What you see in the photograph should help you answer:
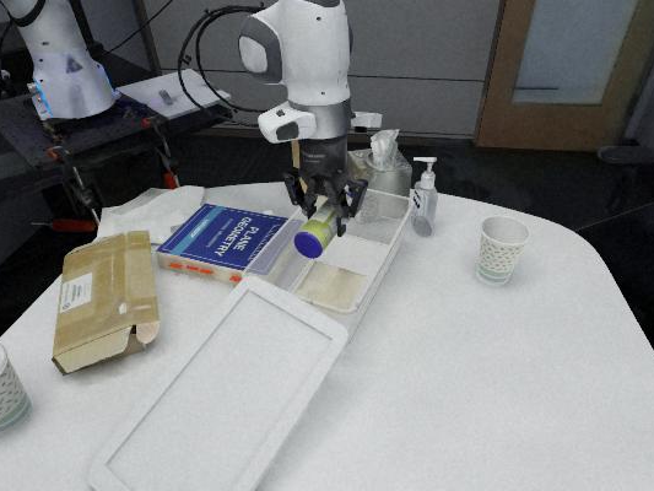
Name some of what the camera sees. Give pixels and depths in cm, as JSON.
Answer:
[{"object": "green spray bottle", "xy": [324, 228], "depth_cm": 69.4}, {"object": "small paper cup", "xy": [502, 236], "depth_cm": 83.3}, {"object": "flat cardboard box", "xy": [87, 319], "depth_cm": 72.3}, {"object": "white bin lid", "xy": [279, 349], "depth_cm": 61.8}]

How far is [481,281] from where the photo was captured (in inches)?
33.08

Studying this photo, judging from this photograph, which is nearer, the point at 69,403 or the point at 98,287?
the point at 69,403

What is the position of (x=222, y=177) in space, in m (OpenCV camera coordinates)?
(-0.603, -0.396, 2.588)

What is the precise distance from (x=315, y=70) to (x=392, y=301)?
431 mm

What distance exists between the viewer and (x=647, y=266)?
1.126 meters

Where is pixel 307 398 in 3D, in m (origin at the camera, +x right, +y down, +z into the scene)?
(-0.025, 0.196, 0.569)

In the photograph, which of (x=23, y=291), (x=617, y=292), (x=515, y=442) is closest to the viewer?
(x=515, y=442)

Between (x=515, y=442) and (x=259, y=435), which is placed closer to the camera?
(x=259, y=435)

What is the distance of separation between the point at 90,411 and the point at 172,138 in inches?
25.28

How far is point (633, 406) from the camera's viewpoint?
2.062ft

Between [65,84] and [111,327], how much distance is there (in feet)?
1.999

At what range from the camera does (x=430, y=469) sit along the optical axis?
57.4 centimetres

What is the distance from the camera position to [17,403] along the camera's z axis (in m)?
0.629

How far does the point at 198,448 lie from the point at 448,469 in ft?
1.065

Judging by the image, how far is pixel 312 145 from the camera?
0.625 m

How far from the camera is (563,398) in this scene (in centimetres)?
64.4

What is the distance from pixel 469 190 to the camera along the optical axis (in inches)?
94.83
